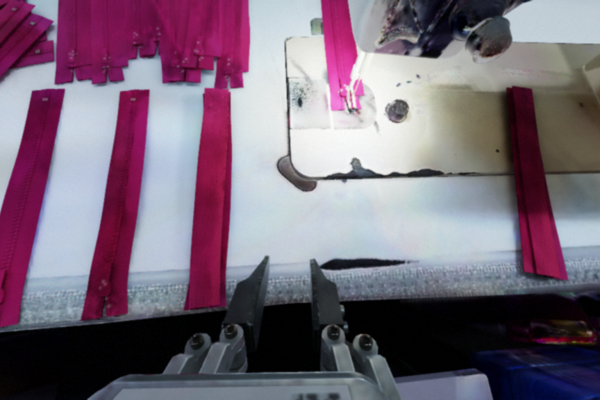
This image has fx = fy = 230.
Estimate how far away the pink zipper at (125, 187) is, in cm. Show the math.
Physical size ≈ 20.8 cm
Endpoints: (105, 306), (143, 89)
Size in pixels = sqrt((143 - 105)^2 + (306 - 89)^2) = 220 px
Distance = focal length * physical size / size in pixels = 230 * 20.8 / 220 = 21.7 cm
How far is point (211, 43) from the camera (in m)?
0.26
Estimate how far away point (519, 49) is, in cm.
29.3
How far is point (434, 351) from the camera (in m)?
0.74
